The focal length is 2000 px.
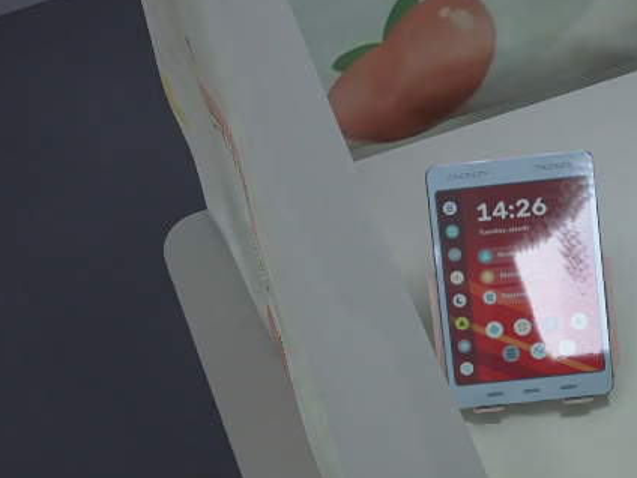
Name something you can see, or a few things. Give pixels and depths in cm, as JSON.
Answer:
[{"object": "tablet stand", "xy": [612, 296], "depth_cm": 161.3}]

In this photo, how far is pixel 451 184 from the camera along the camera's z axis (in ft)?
5.234

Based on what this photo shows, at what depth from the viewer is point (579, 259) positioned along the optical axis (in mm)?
1601

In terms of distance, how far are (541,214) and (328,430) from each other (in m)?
0.323

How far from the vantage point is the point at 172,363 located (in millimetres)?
2579

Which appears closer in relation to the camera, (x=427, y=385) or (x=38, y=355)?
(x=427, y=385)

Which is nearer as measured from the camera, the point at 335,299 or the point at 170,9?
the point at 335,299

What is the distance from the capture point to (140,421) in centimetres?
253.5

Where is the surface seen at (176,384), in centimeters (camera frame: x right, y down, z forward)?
(-18.1, 18.5, 256.1)

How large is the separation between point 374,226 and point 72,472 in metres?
1.805

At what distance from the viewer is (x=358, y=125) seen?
182.7cm

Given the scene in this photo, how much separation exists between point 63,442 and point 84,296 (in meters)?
0.218

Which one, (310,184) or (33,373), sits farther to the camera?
(33,373)

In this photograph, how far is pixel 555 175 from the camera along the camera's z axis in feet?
5.214

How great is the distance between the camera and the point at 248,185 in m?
1.401

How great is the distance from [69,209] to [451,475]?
2.009m

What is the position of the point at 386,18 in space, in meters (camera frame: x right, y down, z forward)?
(0.059, -0.190, 1.728)

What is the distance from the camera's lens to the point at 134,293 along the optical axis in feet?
8.681
